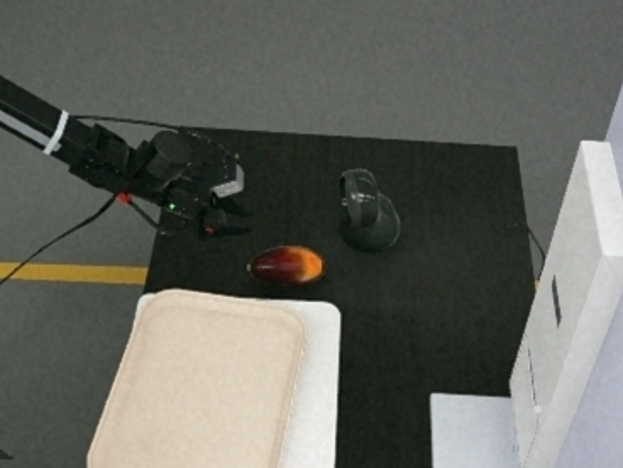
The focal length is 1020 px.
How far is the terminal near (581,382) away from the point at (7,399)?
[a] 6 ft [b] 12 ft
[a]
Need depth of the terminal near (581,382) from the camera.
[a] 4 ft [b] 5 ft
[a]
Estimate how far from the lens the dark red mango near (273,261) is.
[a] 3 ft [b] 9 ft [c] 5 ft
[c]
